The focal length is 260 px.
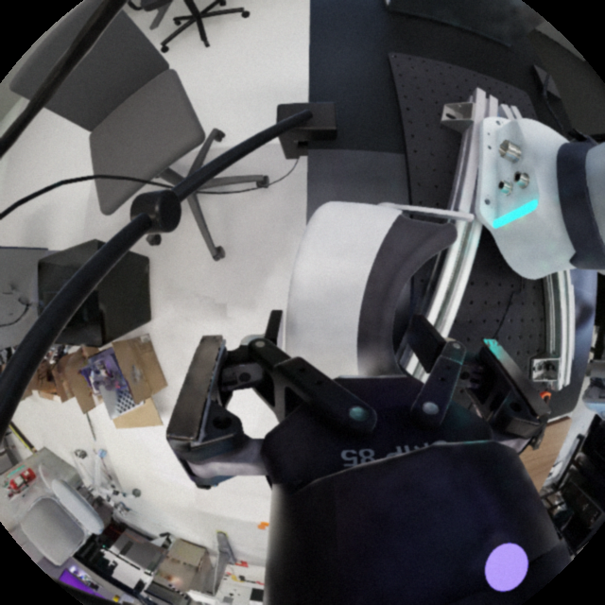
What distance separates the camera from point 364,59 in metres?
0.283

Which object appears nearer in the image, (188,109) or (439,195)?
(439,195)

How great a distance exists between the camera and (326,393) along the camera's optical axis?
8.1cm

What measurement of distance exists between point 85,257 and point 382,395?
4.423 feet

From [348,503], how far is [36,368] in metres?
0.135

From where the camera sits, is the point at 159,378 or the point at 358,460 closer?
the point at 358,460

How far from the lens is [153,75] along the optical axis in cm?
53.4

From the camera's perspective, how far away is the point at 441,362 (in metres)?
0.096

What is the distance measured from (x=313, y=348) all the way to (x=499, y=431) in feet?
0.391

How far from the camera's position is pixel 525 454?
31.8cm

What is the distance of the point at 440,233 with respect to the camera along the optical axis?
156mm

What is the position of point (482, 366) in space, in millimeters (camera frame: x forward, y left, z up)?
(108, -94, -33)

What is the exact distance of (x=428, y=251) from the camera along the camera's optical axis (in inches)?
6.11

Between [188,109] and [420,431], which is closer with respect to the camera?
[420,431]

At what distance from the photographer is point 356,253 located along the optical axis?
15.6 cm

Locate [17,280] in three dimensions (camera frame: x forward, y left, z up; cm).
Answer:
(68.6, 138.1, 10.8)

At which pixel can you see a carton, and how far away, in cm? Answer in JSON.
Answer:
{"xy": [149, 416], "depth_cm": 99.1}

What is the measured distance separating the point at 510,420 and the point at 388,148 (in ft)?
1.139
